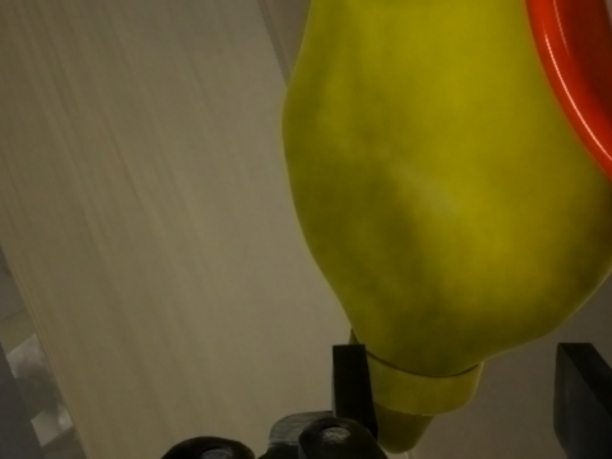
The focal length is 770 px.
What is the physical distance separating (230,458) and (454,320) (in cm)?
6.4

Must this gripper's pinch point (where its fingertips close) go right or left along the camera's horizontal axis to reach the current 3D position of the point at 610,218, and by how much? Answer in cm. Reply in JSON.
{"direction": "right", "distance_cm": 2.3}

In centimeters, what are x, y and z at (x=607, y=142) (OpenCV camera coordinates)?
(3.8, -1.1, 9.7)

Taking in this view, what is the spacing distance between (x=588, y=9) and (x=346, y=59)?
6.6 cm

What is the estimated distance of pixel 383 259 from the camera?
6.49 inches

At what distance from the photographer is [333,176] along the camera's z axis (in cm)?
16.5

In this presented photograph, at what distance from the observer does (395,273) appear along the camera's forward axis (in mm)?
164

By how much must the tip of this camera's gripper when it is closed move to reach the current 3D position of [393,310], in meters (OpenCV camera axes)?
(-0.014, -0.016, 0.000)

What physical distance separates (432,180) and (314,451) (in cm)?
6.1

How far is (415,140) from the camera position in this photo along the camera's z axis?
0.152m

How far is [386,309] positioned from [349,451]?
0.057m

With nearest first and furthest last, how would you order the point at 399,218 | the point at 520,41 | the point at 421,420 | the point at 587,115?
the point at 587,115 → the point at 520,41 → the point at 399,218 → the point at 421,420

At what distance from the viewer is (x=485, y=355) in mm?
167

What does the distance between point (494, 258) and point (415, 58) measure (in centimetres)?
4.2

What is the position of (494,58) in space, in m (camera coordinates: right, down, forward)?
(0.035, -0.032, 0.142)

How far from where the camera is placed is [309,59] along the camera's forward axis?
0.167m

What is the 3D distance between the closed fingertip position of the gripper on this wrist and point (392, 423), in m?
0.029

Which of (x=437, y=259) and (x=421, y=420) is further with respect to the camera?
(x=421, y=420)

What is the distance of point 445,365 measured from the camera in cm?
17.1

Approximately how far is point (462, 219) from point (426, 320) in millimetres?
26

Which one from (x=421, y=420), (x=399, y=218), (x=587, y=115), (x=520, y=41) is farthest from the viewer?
(x=421, y=420)

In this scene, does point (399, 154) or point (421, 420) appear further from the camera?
point (421, 420)

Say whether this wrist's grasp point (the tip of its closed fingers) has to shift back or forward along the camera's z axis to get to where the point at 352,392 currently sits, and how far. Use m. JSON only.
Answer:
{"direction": "back", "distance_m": 0.027}

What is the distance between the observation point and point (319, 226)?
174mm

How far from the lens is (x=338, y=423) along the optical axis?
0.408ft

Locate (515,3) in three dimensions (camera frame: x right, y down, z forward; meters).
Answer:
(0.038, -0.041, 0.138)
